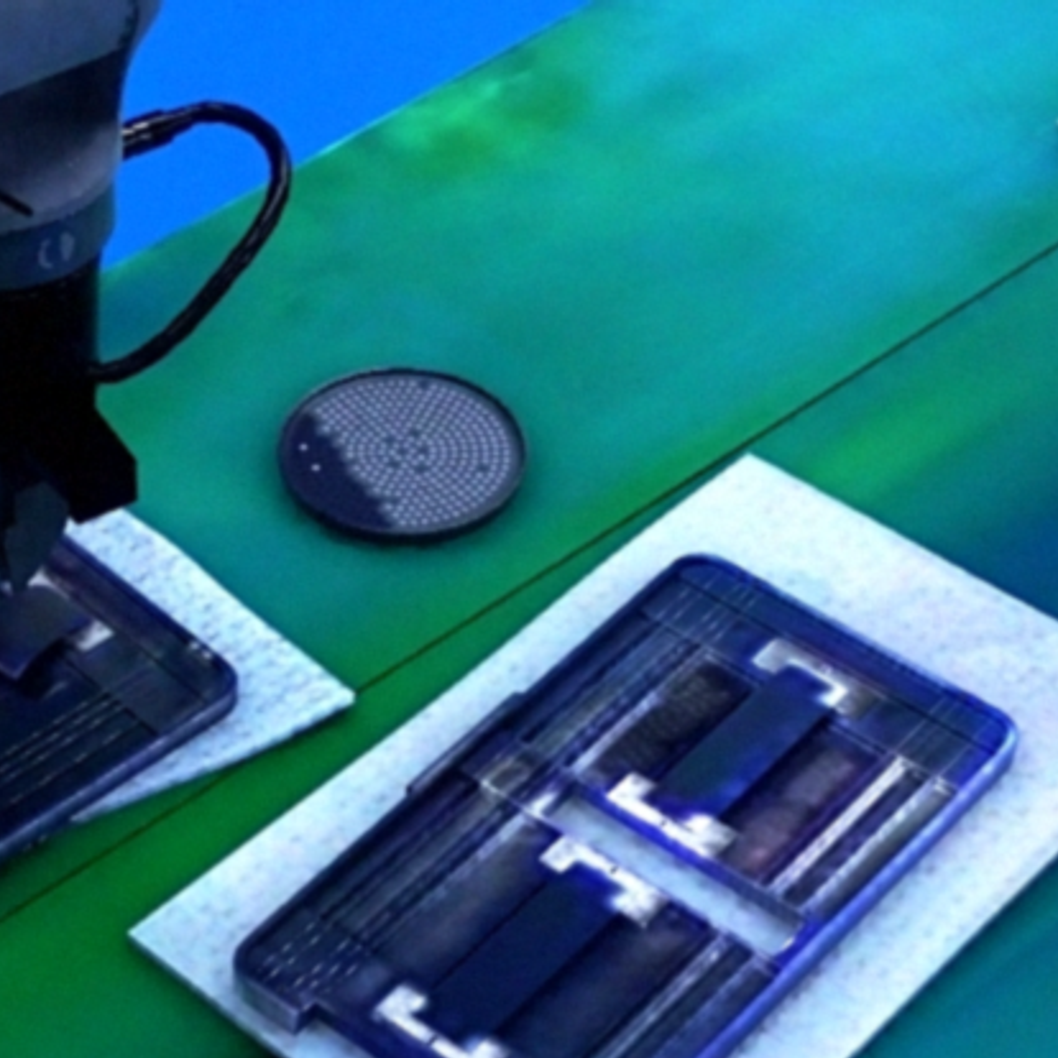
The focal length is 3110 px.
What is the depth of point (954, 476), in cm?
125.0
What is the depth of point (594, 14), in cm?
146.6
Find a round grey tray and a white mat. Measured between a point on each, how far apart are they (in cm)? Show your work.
Round grey tray: at (405, 445), depth ≈ 125.6 cm
White mat: at (750, 514), depth ≈ 123.0 cm
Gap in the image plane ≈ 13.8 cm
Depth gap = 125.6 − 123.0 = 2.6 cm
Straight-line distance = √(gap in the image plane² + depth gap²) = √(13.8² + 2.6²) = 14.0 cm
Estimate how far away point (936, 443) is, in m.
1.264
